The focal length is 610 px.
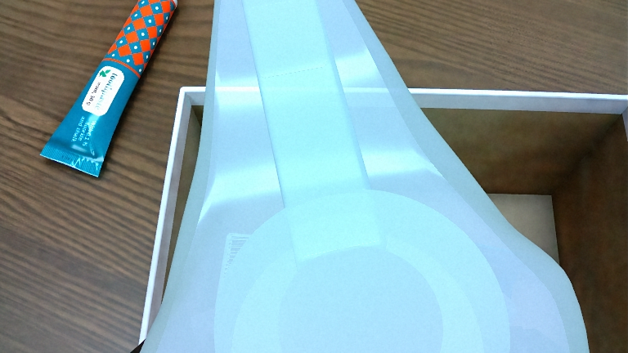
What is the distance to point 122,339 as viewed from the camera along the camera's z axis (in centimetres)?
31.4

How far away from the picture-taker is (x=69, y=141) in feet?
1.140

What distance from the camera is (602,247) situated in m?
0.267

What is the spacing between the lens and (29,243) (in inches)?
13.29

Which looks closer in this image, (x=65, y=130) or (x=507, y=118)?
(x=507, y=118)

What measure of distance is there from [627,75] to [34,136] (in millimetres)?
355

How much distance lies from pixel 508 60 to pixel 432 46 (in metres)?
0.047

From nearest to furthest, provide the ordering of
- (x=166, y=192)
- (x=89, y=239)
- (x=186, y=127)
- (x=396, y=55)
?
1. (x=166, y=192)
2. (x=186, y=127)
3. (x=89, y=239)
4. (x=396, y=55)

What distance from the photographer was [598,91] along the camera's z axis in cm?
36.2

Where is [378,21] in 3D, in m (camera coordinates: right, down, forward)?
(0.041, -0.098, 0.388)

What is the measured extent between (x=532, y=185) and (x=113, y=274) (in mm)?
228

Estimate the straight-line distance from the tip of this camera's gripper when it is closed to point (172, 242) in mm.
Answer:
158

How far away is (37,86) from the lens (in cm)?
37.9

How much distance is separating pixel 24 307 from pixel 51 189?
6.7 cm

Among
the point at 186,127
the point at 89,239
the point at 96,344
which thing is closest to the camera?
the point at 186,127

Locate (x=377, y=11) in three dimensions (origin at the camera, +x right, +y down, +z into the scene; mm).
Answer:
(40, -105, 391)

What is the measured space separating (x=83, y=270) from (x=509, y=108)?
233 millimetres

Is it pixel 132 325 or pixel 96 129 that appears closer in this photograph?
pixel 132 325

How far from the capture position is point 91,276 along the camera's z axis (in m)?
0.329

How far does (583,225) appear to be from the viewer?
28.8cm

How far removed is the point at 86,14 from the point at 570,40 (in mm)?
308

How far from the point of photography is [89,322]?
1.046ft

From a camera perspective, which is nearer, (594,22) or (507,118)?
(507,118)

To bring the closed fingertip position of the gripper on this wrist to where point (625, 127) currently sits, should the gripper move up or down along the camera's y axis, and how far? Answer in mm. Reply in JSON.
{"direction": "up", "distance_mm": 47}

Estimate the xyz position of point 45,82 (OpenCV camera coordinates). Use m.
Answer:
(-0.166, -0.058, 0.380)

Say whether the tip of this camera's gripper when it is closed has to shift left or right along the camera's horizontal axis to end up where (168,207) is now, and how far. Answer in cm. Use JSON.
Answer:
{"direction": "left", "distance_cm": 6.1}

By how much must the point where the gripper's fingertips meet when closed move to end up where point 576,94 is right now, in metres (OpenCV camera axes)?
(0.099, -0.059, 0.149)
